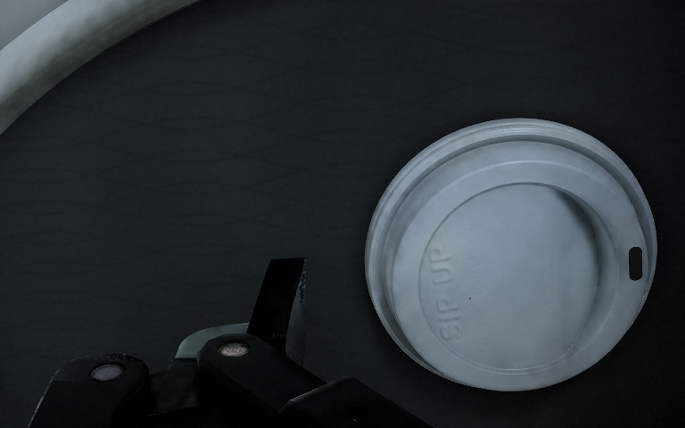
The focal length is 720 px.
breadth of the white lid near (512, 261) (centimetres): 9
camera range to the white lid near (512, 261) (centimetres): 21
